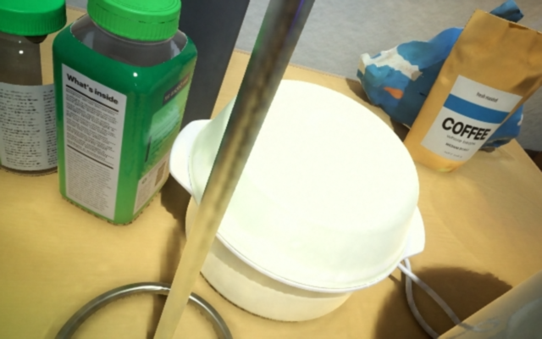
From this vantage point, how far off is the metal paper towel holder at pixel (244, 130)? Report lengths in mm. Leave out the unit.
104

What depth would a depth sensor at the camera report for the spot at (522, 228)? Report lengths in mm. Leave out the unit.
572

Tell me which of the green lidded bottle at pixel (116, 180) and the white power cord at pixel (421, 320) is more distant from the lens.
white power cord

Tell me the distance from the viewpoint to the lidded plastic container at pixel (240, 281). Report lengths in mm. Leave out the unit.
311

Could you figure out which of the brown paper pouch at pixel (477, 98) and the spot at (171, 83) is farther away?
brown paper pouch at pixel (477, 98)

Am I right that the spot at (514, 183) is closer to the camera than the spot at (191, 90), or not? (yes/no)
no

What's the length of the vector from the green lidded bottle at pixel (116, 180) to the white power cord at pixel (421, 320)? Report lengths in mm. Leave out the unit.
319

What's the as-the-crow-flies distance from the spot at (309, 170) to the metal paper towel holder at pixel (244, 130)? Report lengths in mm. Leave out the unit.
171

